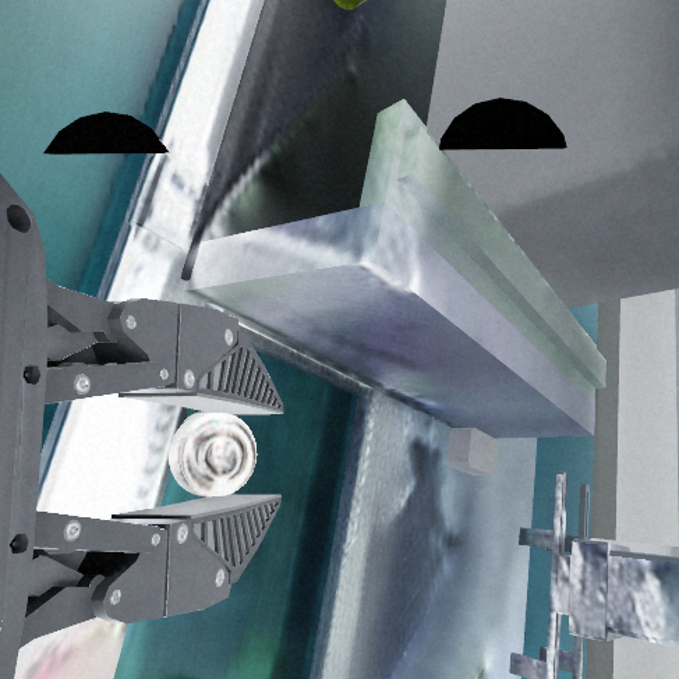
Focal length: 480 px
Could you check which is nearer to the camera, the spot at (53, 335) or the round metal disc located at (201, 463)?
the spot at (53, 335)

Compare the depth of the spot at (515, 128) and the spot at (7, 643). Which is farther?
the spot at (7, 643)

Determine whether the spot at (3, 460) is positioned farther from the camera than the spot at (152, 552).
no

